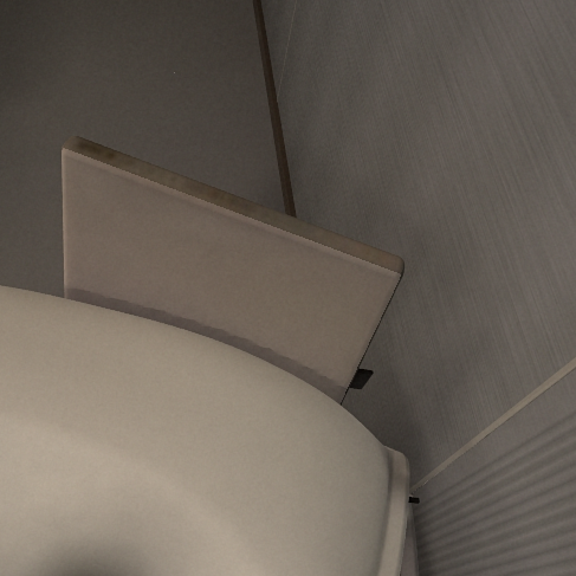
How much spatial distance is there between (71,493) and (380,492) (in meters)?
0.31

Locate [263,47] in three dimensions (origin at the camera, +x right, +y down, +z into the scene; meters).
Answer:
(-0.077, -0.744, 1.975)

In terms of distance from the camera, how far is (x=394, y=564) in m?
0.64

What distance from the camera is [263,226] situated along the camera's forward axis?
0.62 metres

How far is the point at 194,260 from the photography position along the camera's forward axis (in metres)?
0.68

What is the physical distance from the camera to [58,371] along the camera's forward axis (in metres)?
0.58

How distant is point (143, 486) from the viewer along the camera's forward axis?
20.47 inches

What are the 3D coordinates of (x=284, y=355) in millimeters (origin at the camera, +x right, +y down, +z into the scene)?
(-4, 80, 765)

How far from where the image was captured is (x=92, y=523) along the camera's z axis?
51.0cm

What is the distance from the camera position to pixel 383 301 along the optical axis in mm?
648

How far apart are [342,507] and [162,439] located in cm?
17.9

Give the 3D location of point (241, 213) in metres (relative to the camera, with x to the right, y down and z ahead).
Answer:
(-0.044, -0.072, 0.617)

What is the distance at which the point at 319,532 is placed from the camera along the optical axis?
0.56 metres

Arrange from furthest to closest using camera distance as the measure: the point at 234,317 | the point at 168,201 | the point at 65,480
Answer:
1. the point at 234,317
2. the point at 168,201
3. the point at 65,480

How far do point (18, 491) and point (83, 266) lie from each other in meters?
0.29

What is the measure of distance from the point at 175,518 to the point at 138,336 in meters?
0.21

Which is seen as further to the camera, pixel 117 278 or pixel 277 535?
pixel 117 278

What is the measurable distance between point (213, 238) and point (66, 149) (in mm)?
163

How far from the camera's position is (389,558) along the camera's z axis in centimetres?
64.8

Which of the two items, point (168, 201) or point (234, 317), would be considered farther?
point (234, 317)

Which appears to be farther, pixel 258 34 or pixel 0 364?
pixel 258 34

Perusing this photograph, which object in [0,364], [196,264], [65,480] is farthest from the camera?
[196,264]

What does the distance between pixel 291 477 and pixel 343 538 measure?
0.07m
